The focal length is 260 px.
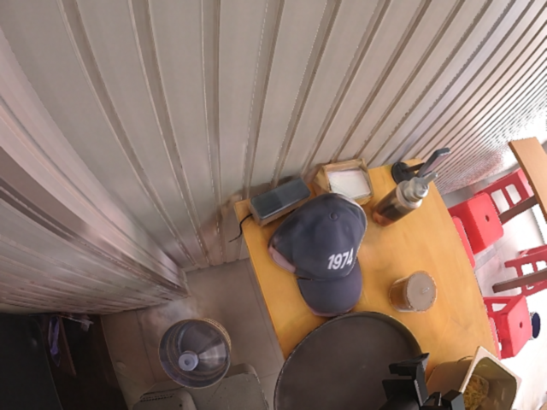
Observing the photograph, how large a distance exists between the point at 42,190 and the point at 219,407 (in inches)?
38.99

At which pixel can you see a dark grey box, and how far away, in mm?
(264, 207), 531 mm

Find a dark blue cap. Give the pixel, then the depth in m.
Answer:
(297,242), 0.497 m

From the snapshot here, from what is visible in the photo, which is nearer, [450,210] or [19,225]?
[19,225]

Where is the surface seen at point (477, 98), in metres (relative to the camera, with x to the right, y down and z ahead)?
(0.514, -0.268, 0.481)

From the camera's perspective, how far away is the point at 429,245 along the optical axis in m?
0.615

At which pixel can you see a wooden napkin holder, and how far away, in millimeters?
(322, 182), 573 millimeters

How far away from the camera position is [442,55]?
324 millimetres

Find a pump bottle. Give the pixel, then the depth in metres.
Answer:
(396,199), 0.519 metres

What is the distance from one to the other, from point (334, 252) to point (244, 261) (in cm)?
85.1

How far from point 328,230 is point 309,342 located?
0.762 ft

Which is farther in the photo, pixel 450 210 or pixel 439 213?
pixel 450 210

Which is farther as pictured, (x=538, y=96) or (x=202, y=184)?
(x=538, y=96)

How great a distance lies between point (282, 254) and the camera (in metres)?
0.516

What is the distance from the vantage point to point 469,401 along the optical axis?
403 mm

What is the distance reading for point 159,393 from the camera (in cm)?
75.3

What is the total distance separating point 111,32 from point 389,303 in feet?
2.228

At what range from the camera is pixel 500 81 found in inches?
16.75

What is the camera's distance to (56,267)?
0.314 meters

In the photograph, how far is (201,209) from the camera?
23.91 inches

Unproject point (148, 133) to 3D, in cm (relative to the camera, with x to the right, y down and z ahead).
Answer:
(-17.4, -9.9, 32.6)
